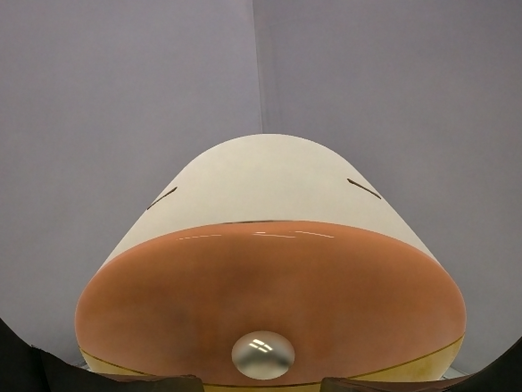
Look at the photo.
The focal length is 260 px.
(1) gripper to the point at column 148, row 116: go left or go right? Use a full sentence.
Solution: The point at column 148, row 116 lies to the gripper's left.
(2) Operator question: is the point at column 78, row 180 to the gripper's left in this view?
Solution: Yes.
(3) Let me know the depth of the point at column 85, row 235. A rough figure will do. Use a full sentence.
Solution: The range from the camera to the point at column 85, row 235 is 11 in.
(4) What's the end-effector-frame vertical offset between the gripper's line and the point at column 148, row 116? A rough figure will do. Use a full sentence.
Solution: On the wrist cam picture, the point at column 148, row 116 is away from where the fingers aim, vertically, by 5 in up.
(5) depth from camera for the point at column 78, row 180
A rough figure will do. Use a full sentence.
Solution: From the lens, the point at column 78, row 180 is about 10 in away.
(6) What is the projected distance from the fingertips to the point at column 148, row 116 along the approach direction? A rough figure will do. Use a full sentence.
Solution: Moving straight along its axis, the tool tip reaches the level of the point at column 148, row 116 after 9 in.
